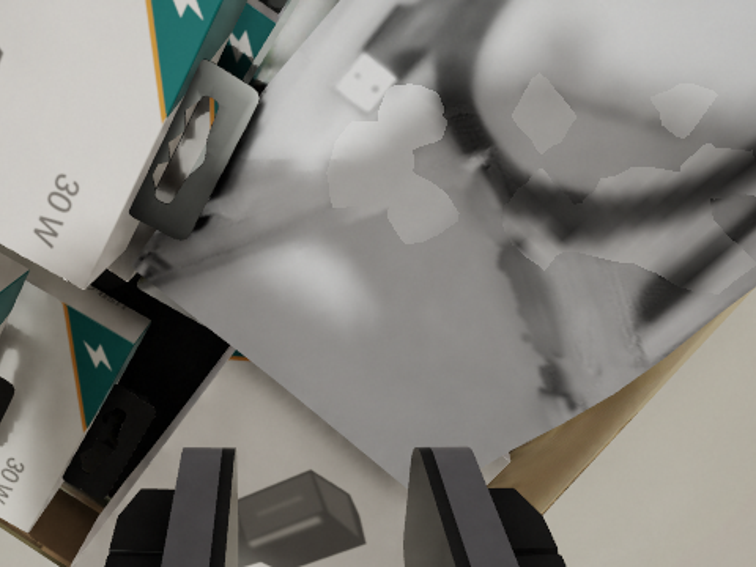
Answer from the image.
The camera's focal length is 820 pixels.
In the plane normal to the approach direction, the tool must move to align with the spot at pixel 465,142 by 0.046 metres right and 0.012 metres up.
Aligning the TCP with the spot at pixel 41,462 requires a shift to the left.
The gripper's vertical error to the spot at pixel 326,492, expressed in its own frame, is 0.121 metres down.
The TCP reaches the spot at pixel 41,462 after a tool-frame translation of 0.091 metres left, 0.121 metres down and 0.167 metres forward.
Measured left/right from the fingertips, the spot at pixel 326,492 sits 0.014 metres right.
